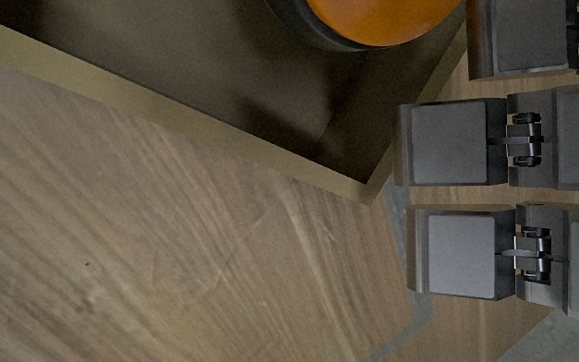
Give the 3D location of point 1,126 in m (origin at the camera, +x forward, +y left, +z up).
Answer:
(0.183, 0.123, 0.024)

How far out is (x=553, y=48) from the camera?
0.455 feet

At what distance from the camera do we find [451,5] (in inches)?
5.89

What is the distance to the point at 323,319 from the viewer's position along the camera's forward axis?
1.180ft

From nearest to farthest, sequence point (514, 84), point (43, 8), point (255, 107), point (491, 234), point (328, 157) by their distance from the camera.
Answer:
point (491, 234), point (43, 8), point (255, 107), point (328, 157), point (514, 84)

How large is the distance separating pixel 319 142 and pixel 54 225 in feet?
0.500

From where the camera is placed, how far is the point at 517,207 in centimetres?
14.0

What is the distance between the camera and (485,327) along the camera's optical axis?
1.762 ft

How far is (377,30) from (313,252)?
0.202m

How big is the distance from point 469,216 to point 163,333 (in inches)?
8.63

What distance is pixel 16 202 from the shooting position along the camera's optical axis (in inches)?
7.85

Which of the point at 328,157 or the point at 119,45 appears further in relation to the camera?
the point at 328,157

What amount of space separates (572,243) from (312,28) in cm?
10.6

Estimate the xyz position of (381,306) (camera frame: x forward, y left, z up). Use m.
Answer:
(0.395, -0.086, -0.116)

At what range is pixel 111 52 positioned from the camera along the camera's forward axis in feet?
0.613

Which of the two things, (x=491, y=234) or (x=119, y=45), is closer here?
(x=491, y=234)

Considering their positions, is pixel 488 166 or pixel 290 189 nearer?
pixel 488 166

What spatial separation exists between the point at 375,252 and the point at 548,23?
243 millimetres

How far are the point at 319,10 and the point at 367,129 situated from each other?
11.0 centimetres

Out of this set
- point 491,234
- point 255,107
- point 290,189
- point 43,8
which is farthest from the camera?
point 290,189

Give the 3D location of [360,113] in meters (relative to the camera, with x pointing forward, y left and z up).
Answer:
(0.245, -0.041, 0.039)

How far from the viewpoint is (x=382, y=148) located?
0.741 ft

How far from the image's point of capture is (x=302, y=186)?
28.1 centimetres
